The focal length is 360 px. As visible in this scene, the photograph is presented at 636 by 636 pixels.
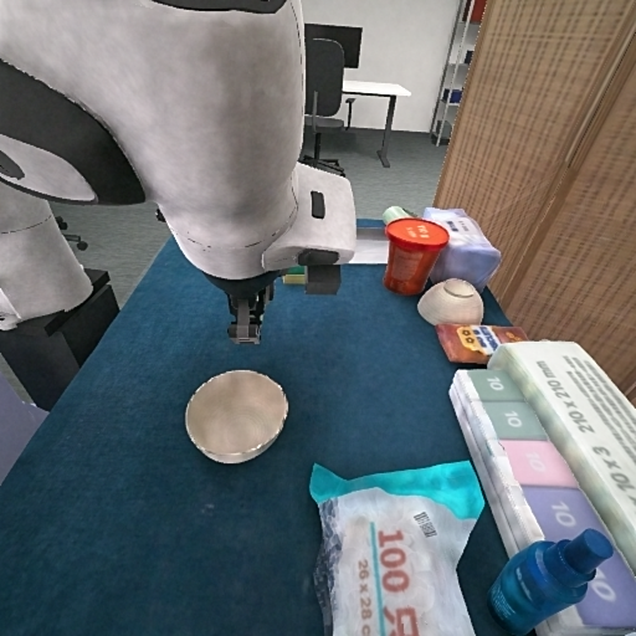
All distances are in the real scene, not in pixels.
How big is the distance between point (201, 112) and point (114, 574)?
1.295 feet

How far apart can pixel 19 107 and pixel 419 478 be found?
39.7 cm

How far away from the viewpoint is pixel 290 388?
0.511 meters

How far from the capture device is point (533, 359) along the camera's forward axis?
18.92 inches

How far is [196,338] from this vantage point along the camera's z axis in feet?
1.901

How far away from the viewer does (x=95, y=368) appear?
517 millimetres

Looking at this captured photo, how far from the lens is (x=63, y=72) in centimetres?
12.7

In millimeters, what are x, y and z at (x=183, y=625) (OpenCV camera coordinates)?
(-114, 260, 303)

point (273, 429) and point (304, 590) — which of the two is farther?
point (273, 429)

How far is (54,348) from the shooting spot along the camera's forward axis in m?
0.601

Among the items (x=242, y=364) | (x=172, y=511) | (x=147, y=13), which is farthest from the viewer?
(x=242, y=364)

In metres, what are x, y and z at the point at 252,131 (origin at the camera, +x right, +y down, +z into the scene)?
(-0.025, -0.073, 0.139)

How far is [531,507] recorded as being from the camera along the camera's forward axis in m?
0.350

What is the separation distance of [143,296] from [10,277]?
0.187 meters

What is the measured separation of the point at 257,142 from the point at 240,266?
0.339ft

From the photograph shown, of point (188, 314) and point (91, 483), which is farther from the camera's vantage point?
point (188, 314)

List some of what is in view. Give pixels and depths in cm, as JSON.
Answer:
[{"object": "blue spray bottle", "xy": [536, 580], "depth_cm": 26.2}, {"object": "white plastic package", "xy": [413, 540], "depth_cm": 31.7}, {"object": "red noodle tub", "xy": [398, 277], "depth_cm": 69.2}, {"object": "beige bowl", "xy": [214, 411], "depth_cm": 45.0}]

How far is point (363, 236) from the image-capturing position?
2.885 feet
